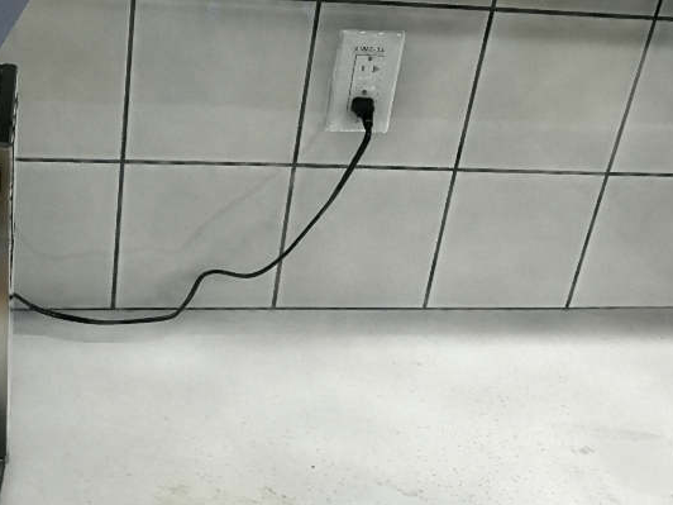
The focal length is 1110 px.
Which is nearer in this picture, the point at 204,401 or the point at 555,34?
the point at 204,401

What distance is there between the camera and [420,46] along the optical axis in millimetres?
1260

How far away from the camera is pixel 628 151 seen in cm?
140.6

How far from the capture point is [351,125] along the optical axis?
50.44 inches

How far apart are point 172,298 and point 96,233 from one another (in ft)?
0.43

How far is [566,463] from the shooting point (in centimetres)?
123.0

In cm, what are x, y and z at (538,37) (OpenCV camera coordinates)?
(23.0, -24.7, 129.1)

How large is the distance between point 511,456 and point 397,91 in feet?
1.40

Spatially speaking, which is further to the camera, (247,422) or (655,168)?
(655,168)

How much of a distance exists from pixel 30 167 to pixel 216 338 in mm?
301

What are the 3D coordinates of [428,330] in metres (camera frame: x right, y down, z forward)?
(0.115, 0.099, 1.414)

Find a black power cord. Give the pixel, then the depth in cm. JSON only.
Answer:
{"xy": [101, 323], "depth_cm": 124.7}

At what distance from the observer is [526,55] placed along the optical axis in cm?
129.9

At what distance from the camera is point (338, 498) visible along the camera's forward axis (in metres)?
1.12

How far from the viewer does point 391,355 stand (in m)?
1.35

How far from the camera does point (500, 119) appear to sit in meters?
1.34

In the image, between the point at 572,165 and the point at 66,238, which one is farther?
the point at 572,165

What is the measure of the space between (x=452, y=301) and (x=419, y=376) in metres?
0.17

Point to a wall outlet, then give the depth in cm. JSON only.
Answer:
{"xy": [358, 61], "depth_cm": 124.1}
